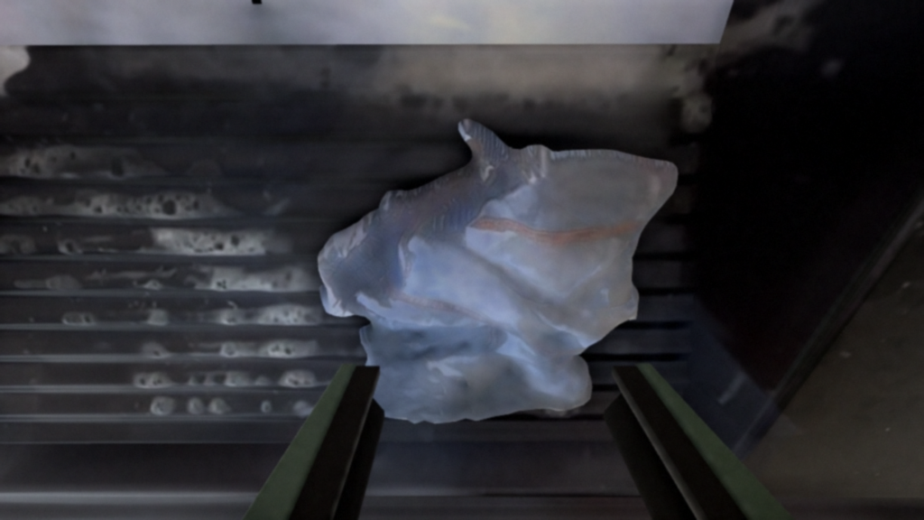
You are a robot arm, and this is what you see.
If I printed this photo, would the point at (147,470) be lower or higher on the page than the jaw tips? In the photo, the point at (147,470) appears lower than the jaw tips.
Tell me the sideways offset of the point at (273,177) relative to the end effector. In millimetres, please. Looks like 107 mm left.
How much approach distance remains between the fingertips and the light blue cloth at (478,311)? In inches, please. Estimated 1.9 in.
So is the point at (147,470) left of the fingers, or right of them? Confirmed: left.
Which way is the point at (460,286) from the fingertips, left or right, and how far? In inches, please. 0.5 in left, approximately.
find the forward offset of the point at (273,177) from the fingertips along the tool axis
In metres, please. 0.078 m or so.
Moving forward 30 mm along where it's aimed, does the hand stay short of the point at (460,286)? Yes.
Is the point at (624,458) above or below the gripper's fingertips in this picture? In the picture, the point at (624,458) is below the gripper's fingertips.
